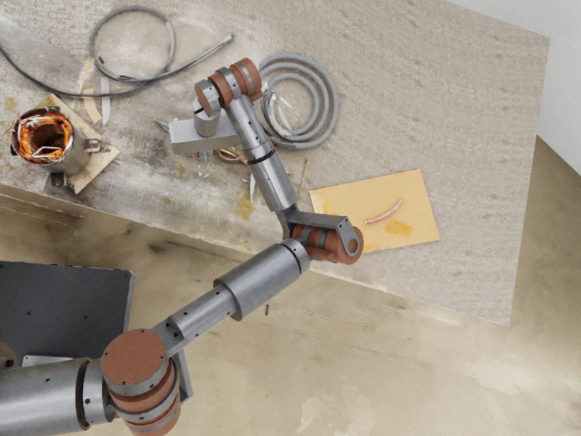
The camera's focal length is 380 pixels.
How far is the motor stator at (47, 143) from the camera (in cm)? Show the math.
Real size: about 11.9 cm
Endpoints: (31, 163), (68, 119)
Size in the image = sqrt((68 - 31)^2 + (163 - 119)^2) = 57 px
Distance from the camera = focal length * real size / size in the image = 380 * 11.9 / 57 = 79.3 cm
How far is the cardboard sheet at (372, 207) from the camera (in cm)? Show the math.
Real size: about 18.2 cm
Endpoints: (367, 179), (381, 249)
Size in the image = sqrt((381 - 367)^2 + (249 - 179)^2) = 71 px
Distance from the camera = focal length * real size / size in the image = 380 * 18.2 / 71 = 97.4 cm
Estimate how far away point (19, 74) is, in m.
0.91
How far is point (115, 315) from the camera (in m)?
1.39
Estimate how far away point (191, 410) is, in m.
1.73
